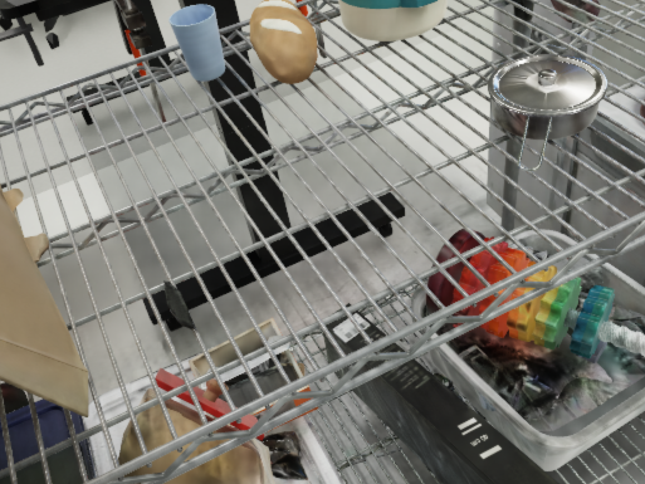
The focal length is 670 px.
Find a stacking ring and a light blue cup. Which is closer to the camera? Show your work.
Stacking ring: pixel (589, 318), depth ≈ 89.6 cm
Light blue cup: pixel (203, 66), depth ≈ 71.8 cm
Compare the depths: 71.8 < 89.6
Closer to the camera: light blue cup
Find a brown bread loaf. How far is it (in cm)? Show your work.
Pixel: (283, 34)
Endpoints: (257, 54), (311, 25)
Size in pixels = sqrt((311 - 257)^2 + (54 - 25)^2) = 61 px
Actual size ≈ 6.5 cm
Distance = focal length * actual size / size in pixels = 670 * 6.5 / 61 = 71.4 cm
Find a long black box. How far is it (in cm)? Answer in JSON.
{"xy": [402, 399], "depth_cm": 96.8}
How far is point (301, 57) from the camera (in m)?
0.678
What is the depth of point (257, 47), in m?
0.704
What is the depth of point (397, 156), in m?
1.808
